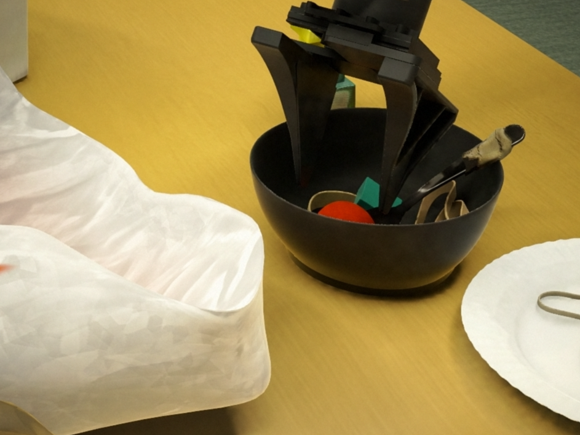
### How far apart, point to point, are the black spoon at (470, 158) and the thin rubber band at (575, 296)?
4.6 in

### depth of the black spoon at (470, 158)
33.5 in

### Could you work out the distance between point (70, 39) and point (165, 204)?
17.2 in

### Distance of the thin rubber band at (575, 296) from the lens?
32.4 in

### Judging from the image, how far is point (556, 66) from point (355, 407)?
21.7 in

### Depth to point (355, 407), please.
28.4 in

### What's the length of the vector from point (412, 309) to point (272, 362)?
4.3 in

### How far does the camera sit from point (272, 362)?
29.7 in

